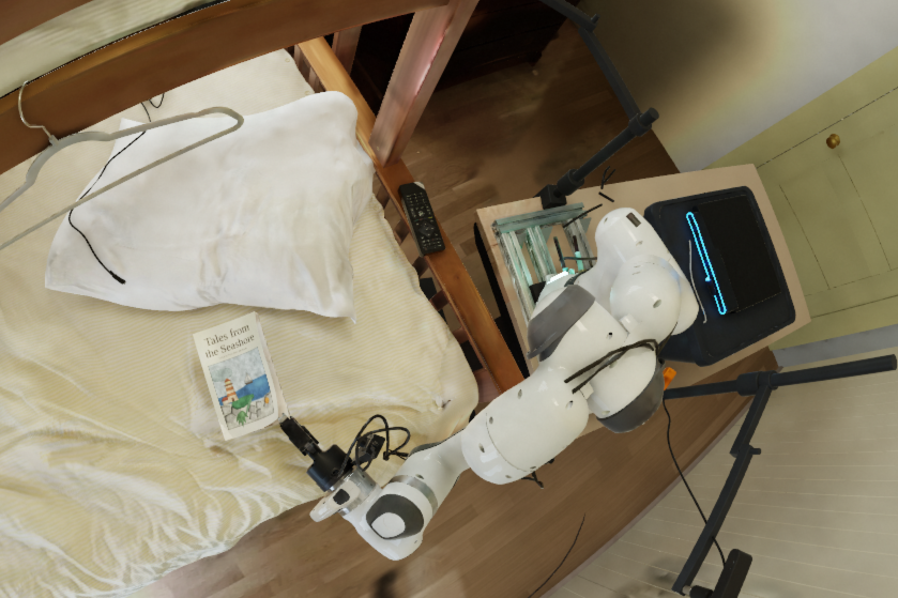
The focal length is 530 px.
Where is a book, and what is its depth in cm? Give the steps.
Pixel: (244, 389)
Edges: (224, 323), (258, 430)
Apparent size = sqrt((258 - 224)^2 + (430 - 323)^2) = 112 px
True size: about 20.0 cm
Distance = focal length * true size / apparent size = 530 * 20.0 / 112 = 94.6 cm
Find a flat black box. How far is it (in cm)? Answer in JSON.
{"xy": [734, 249], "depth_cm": 107.2}
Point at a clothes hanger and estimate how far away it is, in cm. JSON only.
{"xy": [30, 175], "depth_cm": 50.9}
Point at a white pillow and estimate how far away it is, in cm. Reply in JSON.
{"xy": [270, 227], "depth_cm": 96.7}
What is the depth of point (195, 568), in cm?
172.8
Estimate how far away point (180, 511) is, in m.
0.996
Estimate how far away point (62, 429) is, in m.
1.008
